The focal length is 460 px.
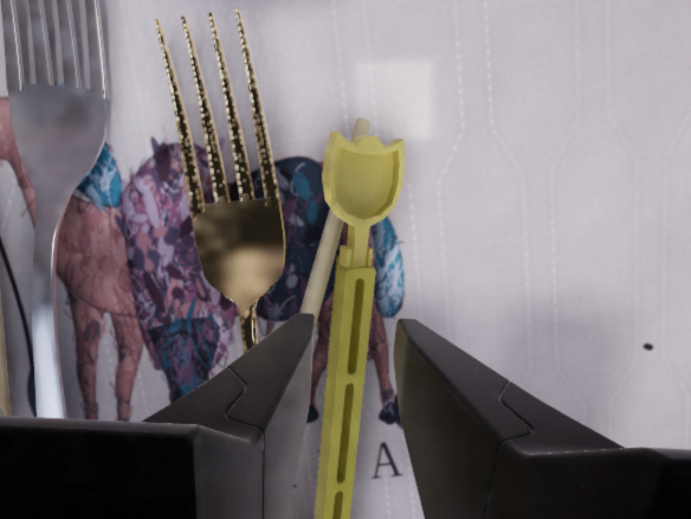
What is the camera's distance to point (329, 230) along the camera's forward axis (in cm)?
13.0

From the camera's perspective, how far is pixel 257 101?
0.388 feet

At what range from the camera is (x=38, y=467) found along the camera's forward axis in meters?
0.033

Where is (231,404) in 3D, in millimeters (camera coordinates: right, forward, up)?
(-15, 61, -19)

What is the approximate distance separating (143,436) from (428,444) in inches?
2.35

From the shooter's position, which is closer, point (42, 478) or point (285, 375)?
point (42, 478)

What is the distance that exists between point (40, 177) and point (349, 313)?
9.2 cm

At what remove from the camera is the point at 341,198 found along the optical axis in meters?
0.124

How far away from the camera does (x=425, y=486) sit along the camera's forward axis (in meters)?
0.083

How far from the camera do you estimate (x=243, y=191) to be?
0.127 metres

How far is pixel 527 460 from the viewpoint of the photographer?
0.169ft

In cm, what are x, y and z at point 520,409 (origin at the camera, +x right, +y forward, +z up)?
(2.4, 6.6, -2.1)

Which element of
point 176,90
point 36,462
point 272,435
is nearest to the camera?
point 36,462

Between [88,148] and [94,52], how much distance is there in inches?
0.98

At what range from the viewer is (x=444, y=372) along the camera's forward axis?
0.076 m

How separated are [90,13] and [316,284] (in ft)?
0.300

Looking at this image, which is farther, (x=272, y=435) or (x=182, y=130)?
(x=182, y=130)
